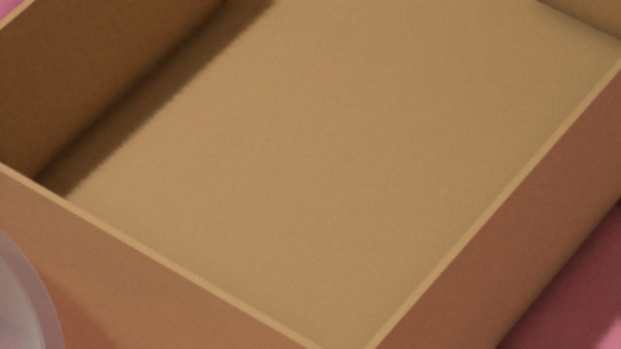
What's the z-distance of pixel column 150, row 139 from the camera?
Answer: Approximately 567 millimeters.
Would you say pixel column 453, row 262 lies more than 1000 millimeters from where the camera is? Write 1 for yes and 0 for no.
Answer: 0
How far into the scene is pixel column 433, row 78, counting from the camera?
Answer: Approximately 584 millimeters.
